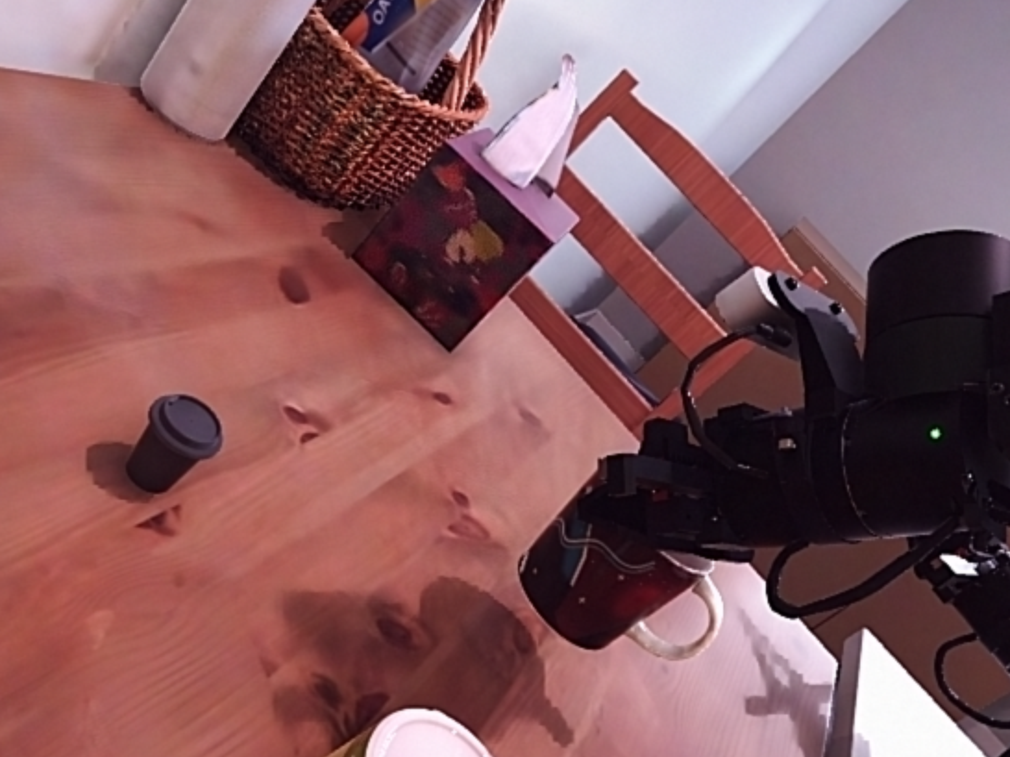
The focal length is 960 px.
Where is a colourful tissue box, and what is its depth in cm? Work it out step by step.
Location: (487, 197)
Endpoints: (396, 301), (580, 109)
Size in the image = sqrt((580 - 396)**2 + (301 - 109)**2) = 266 px
Actual size ~ 21.0 cm
Depth = focal length * actual size / size in the image = 960 * 21.0 / 266 = 75.8 cm
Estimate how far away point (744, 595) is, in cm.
86.3
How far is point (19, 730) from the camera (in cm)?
33.9
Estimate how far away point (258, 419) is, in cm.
54.7
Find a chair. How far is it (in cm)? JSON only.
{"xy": [705, 187], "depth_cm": 132.7}
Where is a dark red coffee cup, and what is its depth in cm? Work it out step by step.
Location: (615, 582)
Endpoints: (546, 528), (702, 650)
Size in the image = sqrt((702 - 546)**2 + (650 - 528)**2) = 198 px
Actual size ~ 10.6 cm
Depth = focal length * actual size / size in the image = 960 * 10.6 / 198 = 51.4 cm
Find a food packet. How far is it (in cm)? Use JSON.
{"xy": [400, 39], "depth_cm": 73.6}
